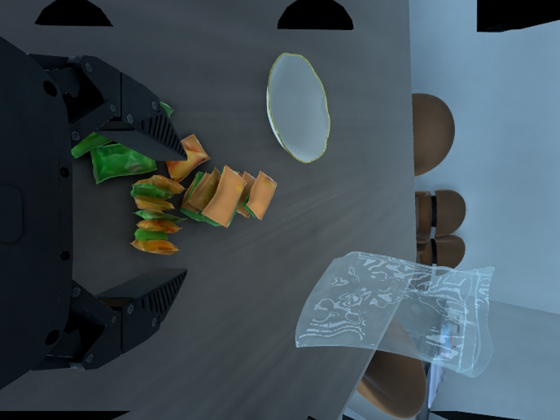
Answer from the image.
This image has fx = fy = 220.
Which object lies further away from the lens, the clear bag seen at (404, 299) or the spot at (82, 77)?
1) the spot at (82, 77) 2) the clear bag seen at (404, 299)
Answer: 2) the clear bag seen at (404, 299)
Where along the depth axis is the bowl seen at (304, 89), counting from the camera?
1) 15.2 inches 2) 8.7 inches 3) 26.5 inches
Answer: 1) 15.2 inches
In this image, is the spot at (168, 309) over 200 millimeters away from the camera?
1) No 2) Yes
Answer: 1) No
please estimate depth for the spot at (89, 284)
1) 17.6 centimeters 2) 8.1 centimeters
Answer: 1) 17.6 centimeters
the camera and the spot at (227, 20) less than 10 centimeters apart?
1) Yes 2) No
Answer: 2) No
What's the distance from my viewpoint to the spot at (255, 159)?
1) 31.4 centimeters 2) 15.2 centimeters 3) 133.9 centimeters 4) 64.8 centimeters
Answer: 1) 31.4 centimeters
